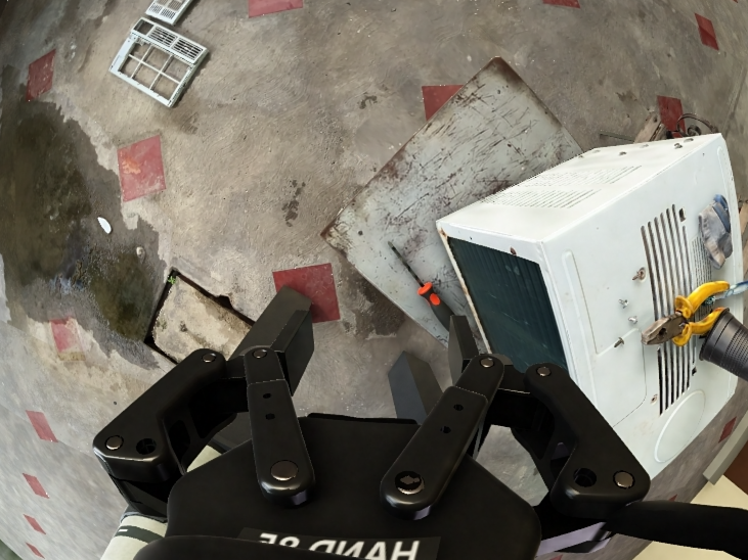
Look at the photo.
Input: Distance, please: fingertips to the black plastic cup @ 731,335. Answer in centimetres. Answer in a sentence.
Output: The black plastic cup @ 731,335 is 43.7 cm away.
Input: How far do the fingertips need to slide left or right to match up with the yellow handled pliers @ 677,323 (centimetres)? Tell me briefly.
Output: 30.7 cm right or so.
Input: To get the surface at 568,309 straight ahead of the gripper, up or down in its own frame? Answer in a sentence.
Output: You'd move down.
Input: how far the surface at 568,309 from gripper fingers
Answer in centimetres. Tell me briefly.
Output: 20.1 cm away.
